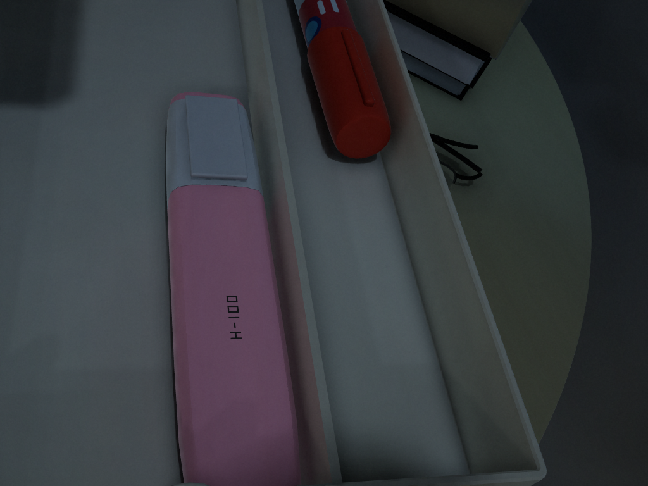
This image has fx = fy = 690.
the black eyeglasses at (447, 169) distance to camera: 42.7 cm
which farther the point at (366, 217) vs the pink highlighter at (215, 372): The point at (366, 217)
sensor-to-book at (424, 44) distance: 46.8 cm
